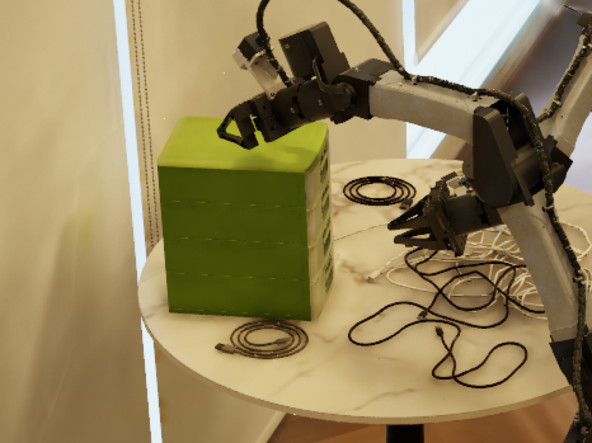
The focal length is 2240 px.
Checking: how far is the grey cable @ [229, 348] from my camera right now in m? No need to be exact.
3.2 meters

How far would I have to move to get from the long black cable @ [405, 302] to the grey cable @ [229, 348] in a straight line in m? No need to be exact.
0.3 meters

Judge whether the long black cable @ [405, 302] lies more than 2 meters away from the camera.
yep

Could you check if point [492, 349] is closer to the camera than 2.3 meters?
nope

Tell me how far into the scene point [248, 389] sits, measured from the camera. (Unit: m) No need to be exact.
3.1 meters

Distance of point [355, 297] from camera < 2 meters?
nope

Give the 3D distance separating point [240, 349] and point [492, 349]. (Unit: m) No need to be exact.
0.4 meters

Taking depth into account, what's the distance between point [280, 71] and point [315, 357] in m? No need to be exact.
0.4 meters

